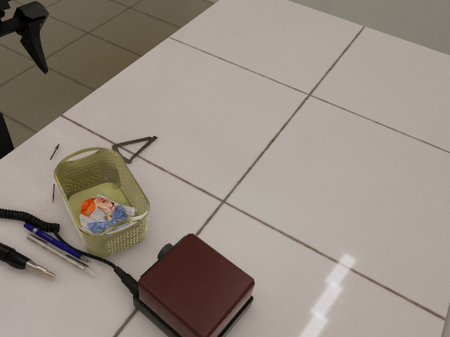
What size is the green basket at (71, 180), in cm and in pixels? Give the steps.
Real size: about 20.8 cm
Edges: (81, 149), (128, 248)
Size in pixels = sqrt((128 - 81)^2 + (248 - 149)^2) = 110 px
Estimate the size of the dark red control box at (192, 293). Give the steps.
Real size: about 15.9 cm
Edges: (155, 262), (232, 326)
Size in pixels = sqrt((232 - 155)^2 + (326 - 262)^2) = 100 px
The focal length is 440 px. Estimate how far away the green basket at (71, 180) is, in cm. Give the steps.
Depth = focal length * real size / size in pixels = 440 * 20.8 / 110 = 83.2 cm
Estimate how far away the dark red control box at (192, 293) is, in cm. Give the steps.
Depth = focal length * real size / size in pixels = 440 * 15.9 / 100 = 70.0 cm
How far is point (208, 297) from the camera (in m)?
0.65
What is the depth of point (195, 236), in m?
0.72
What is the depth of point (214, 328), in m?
0.62
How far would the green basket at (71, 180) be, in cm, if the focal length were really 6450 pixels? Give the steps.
Depth = focal length * real size / size in pixels = 6450 * 20.8 / 110 = 1219.6 cm
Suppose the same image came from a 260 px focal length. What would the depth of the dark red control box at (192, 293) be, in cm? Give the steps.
Depth = focal length * real size / size in pixels = 260 * 15.9 / 100 = 41.3 cm
